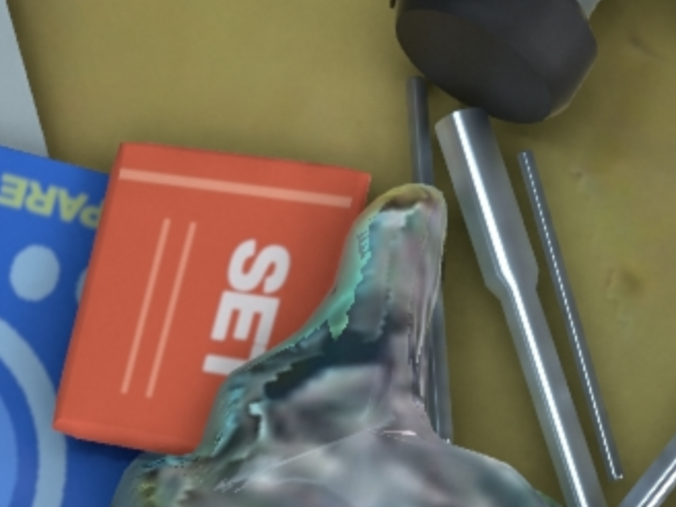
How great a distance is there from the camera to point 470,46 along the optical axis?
1158mm

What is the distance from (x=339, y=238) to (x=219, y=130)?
0.174 ft

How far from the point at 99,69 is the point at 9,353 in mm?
90

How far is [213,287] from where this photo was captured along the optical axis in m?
1.149

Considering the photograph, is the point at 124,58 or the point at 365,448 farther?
the point at 124,58

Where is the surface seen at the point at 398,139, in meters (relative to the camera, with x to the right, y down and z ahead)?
(0.017, -0.031, 1.189)

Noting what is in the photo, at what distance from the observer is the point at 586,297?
1.174 metres

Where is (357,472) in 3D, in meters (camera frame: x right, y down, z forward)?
(0.005, 0.056, 1.111)

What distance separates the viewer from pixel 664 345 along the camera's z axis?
1170mm

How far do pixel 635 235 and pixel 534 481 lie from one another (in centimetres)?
7.6

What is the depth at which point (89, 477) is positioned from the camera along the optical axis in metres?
1.142

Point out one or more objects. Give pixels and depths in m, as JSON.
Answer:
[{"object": "long socket wrench", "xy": [487, 227], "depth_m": 1.165}, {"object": "clear plastic bag", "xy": [301, 448], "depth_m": 1.115}, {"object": "orange package", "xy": [192, 250], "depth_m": 1.153}]

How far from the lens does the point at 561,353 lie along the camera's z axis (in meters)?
1.168

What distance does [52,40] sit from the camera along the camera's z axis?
1.195m

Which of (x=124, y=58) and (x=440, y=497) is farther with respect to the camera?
(x=124, y=58)

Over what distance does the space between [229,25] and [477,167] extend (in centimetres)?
8.3

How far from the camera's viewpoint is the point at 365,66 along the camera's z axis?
3.925 ft
